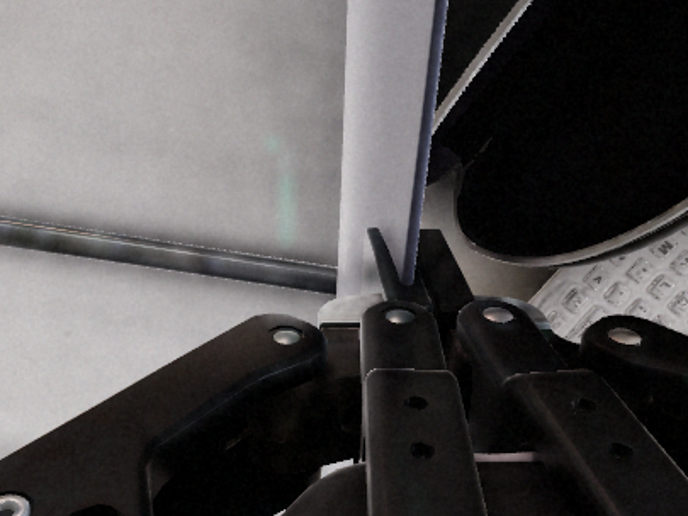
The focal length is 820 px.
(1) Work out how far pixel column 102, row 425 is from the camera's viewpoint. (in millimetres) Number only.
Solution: 98
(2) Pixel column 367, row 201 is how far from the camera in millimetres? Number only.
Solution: 179
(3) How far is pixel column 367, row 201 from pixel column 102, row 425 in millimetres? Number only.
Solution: 94
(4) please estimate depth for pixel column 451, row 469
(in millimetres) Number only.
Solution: 87
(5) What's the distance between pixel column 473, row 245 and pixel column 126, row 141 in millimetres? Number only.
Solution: 139
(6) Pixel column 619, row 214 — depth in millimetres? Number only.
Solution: 226
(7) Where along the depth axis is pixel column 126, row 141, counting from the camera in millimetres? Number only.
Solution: 296
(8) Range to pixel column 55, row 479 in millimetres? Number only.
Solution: 89
